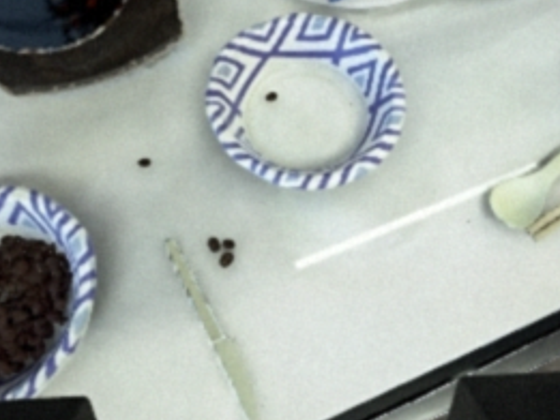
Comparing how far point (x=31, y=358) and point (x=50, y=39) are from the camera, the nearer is point (x=50, y=39).
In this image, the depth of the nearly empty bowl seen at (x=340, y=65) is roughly 364 millimeters.
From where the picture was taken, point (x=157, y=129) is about 356 millimeters away.
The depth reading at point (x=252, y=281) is 324 millimeters.
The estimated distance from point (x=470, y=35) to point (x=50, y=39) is 339 millimeters.
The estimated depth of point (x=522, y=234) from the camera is 338 millimeters.
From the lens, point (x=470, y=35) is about 386 millimeters away.
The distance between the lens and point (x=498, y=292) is 326 millimeters.
